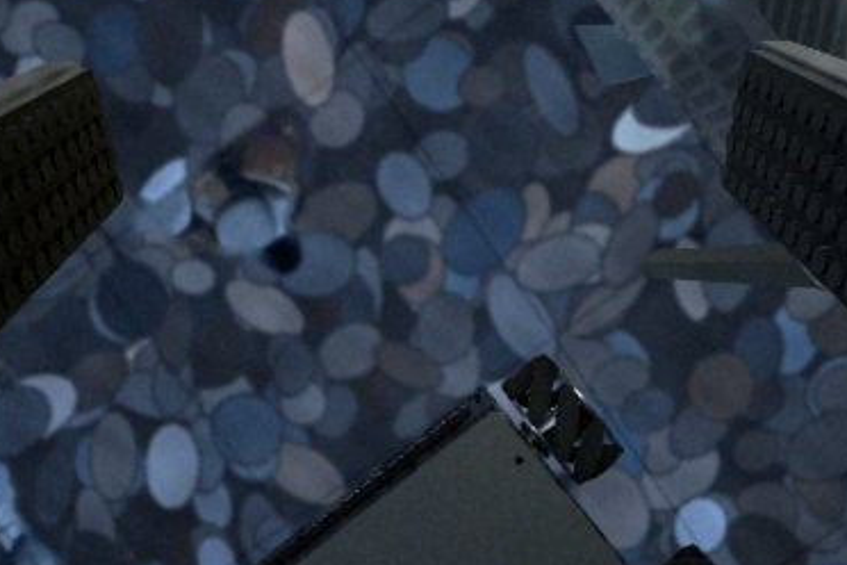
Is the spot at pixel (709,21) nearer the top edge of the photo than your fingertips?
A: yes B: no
A
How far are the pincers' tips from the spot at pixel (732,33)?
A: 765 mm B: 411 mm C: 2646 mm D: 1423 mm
B
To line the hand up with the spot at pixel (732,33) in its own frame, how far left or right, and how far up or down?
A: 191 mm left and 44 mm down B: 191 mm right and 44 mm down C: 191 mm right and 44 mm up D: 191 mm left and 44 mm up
B
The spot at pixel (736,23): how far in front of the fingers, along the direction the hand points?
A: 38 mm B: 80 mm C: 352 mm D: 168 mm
C
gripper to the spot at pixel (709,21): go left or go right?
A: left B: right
B
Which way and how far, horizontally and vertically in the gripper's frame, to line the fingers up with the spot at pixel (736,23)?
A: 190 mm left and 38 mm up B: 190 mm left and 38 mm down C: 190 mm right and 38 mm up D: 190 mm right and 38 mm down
D
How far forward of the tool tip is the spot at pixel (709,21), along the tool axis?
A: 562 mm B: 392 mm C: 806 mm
B
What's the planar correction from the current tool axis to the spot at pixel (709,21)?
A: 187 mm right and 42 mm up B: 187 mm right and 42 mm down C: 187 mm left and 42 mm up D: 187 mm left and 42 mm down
B
